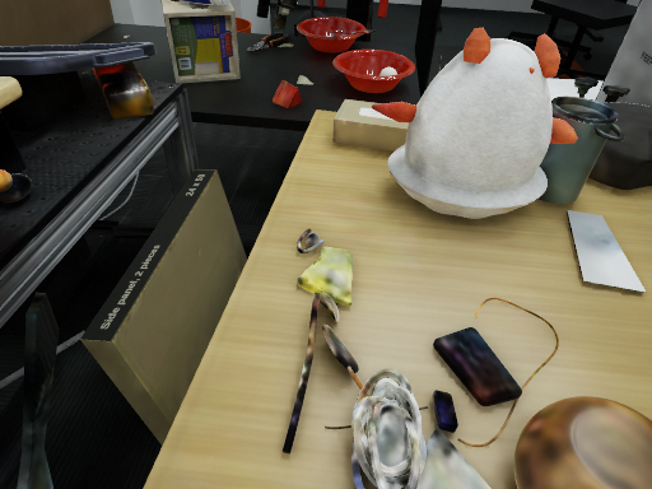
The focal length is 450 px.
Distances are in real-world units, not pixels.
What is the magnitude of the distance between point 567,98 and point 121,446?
1.194 metres

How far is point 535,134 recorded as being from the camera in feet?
1.714

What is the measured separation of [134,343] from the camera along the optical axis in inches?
23.82

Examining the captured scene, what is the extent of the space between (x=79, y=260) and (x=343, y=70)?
1.126 m

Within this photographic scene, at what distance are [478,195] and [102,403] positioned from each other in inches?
44.09

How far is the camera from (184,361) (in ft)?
2.404

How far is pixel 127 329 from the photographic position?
1.944ft

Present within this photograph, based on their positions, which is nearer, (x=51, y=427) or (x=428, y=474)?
(x=428, y=474)

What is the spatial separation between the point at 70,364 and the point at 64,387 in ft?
0.243

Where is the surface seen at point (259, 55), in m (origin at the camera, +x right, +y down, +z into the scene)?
(-0.165, -0.468, 1.118)

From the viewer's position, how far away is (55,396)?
1210 mm

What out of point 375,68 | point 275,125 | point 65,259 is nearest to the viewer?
point 275,125

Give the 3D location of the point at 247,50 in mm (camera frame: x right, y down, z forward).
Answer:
(-194, -481, 1119)

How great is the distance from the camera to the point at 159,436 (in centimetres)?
72.0

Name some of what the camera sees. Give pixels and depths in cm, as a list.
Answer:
- glossy container [129,88]: 66.1 cm
- phone [481,373]: 41.7 cm
- red toy block [288,91]: 89.3 cm
- wooden shape sorter cube [196,47]: 94.6 cm

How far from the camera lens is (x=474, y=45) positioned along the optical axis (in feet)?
1.622

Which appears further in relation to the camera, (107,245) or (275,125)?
(107,245)

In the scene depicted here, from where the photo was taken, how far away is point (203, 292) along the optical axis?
0.804m
